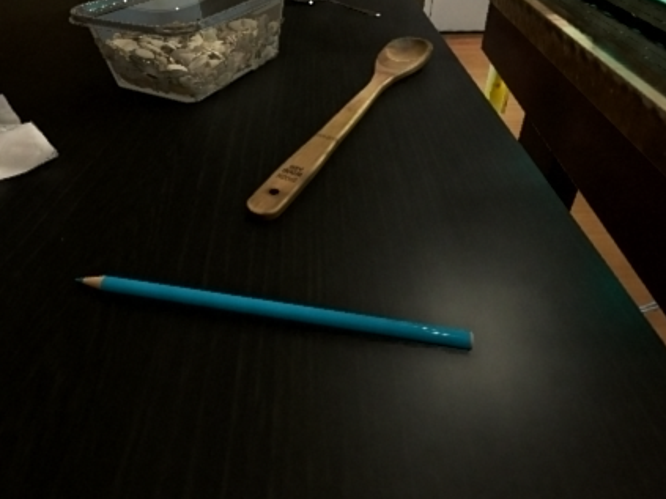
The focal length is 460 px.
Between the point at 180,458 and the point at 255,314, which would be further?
the point at 255,314

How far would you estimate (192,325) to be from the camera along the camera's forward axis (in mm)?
201

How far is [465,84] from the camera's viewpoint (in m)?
0.390

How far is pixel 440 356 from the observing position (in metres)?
0.193

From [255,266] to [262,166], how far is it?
0.090 m

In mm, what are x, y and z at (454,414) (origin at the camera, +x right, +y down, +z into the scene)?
(42, 55, 176)

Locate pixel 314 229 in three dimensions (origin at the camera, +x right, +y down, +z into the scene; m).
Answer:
(-0.011, -0.013, 0.247)

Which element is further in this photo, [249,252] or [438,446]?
[249,252]

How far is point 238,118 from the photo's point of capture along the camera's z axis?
339 millimetres

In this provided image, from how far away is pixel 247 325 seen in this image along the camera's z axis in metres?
0.201

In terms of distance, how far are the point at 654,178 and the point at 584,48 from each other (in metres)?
0.110

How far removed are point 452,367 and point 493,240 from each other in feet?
0.267

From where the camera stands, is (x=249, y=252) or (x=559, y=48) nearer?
(x=249, y=252)

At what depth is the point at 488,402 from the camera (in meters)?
0.180

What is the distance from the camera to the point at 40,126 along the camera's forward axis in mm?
328

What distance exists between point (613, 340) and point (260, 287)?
0.147m

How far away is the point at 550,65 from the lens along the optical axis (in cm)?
37.9

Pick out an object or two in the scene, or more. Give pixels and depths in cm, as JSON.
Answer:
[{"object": "wooden spoon", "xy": [317, 151], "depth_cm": 29.0}, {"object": "blue rod", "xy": [325, 317], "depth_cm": 19.6}]
